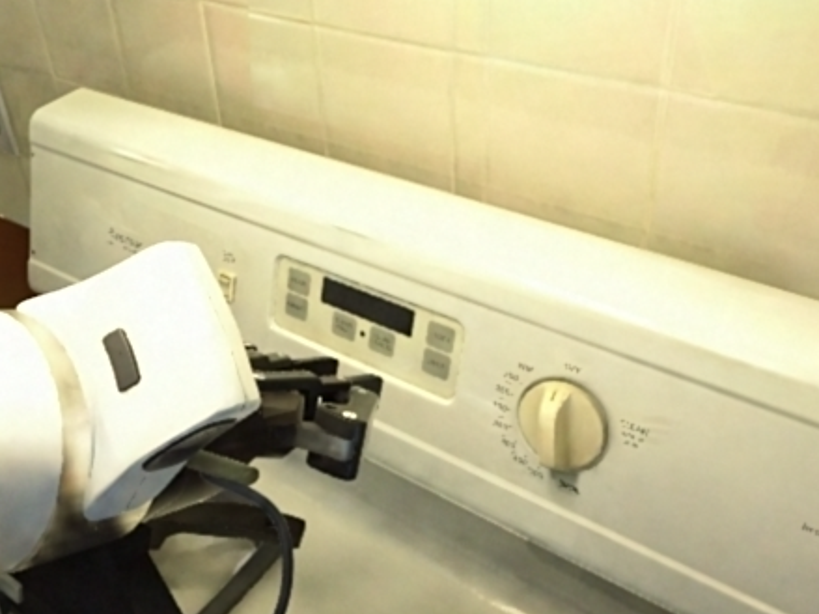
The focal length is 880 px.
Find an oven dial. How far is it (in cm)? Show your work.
Position in the image: (551, 405)
Edges: (541, 382), (583, 466)
Apparent size = √((583 − 541)² + (466 − 382)²) = 94 px
Actual size ≈ 5.1 cm
Distance = focal length × actual size ÷ apparent size = 880 × 5.1 ÷ 94 = 47.7 cm
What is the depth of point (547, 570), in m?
0.593
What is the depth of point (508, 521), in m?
0.528
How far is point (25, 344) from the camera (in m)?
0.284
